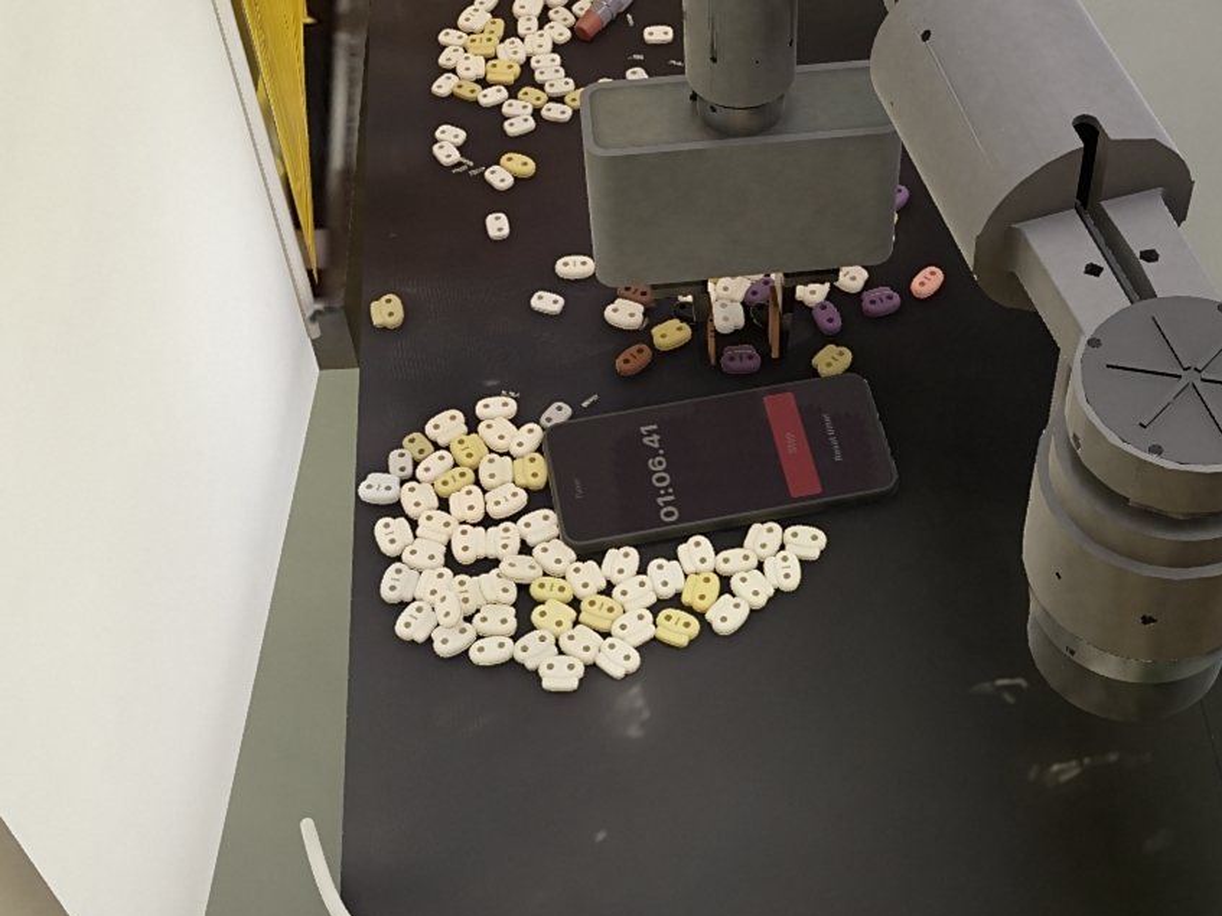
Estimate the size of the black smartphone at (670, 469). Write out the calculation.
True size ≈ 16.3 cm
Edge pixels: (551, 491), (884, 431)
Size in the image = √((884 − 551)² + (491 − 431)²) = 338 px
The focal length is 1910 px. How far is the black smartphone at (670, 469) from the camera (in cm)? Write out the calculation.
Depth = focal length × true size / size in the image = 1910 × 16.3 / 338 = 92.1 cm
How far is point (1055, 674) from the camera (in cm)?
62.3
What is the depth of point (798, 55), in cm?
110.2
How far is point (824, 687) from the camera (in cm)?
84.8
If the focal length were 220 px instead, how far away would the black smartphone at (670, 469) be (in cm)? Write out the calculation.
Depth = focal length × true size / size in the image = 220 × 16.3 / 338 = 10.6 cm
